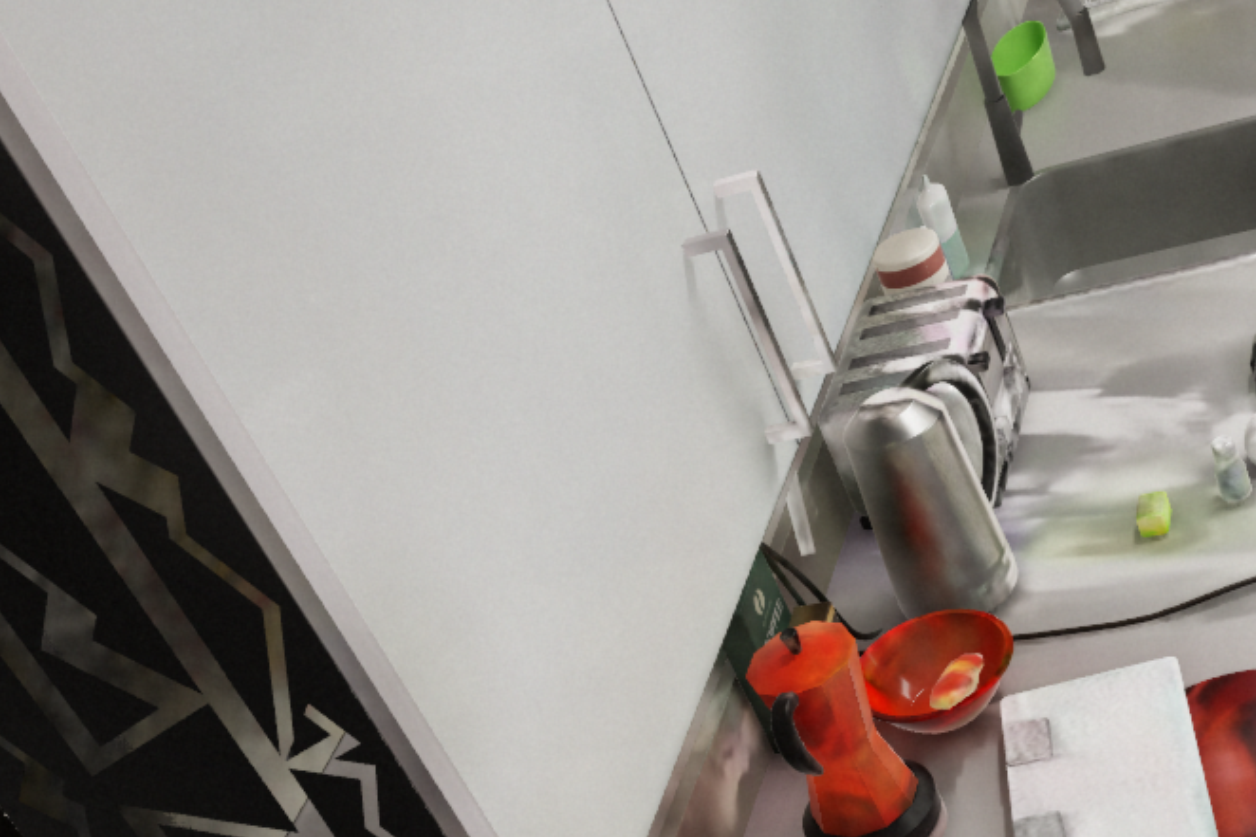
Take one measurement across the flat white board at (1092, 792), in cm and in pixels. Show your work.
True span ≈ 17.1 cm
Edge pixels: (1011, 809), (1202, 771)
Span in the image = √((1202 − 1011)² + (809 − 771)²) = 195 px
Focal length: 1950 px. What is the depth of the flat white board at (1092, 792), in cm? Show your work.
Distance from the camera = focal length × true span ÷ span in the image = 1950 × 17.1 ÷ 195 = 171.0 cm
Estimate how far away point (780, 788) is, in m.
1.964
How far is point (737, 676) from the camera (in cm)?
195.1
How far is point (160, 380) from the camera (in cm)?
86.2
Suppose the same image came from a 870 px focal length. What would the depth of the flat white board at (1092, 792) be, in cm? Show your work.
Distance from the camera = focal length × true span ÷ span in the image = 870 × 17.1 ÷ 195 = 76.3 cm
